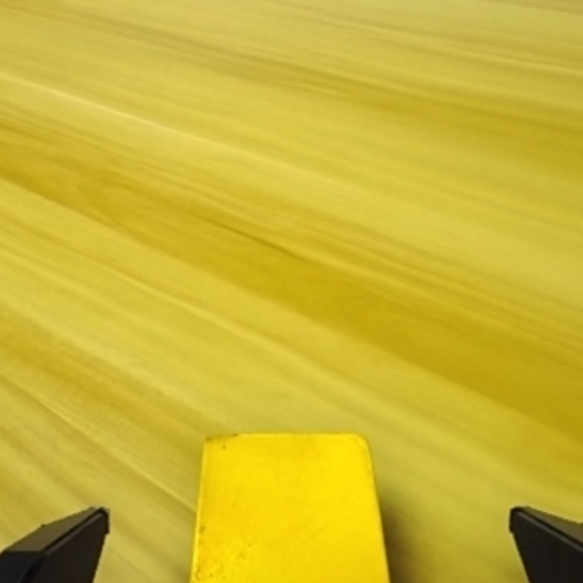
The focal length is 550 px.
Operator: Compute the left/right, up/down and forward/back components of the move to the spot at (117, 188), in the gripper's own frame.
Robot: 0.089 m to the left, 0.061 m up, 0.177 m forward
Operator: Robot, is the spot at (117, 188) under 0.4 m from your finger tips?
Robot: yes
